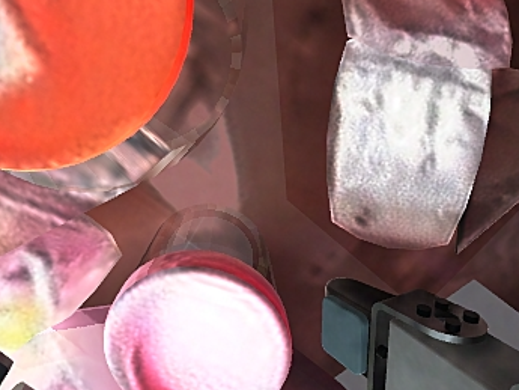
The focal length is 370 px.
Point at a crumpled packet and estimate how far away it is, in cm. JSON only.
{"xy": [450, 33], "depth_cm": 20.1}
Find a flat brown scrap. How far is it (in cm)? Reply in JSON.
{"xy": [513, 170], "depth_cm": 22.2}
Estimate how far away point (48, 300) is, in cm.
19.2
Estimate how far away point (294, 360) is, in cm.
21.2
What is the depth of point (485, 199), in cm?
22.7
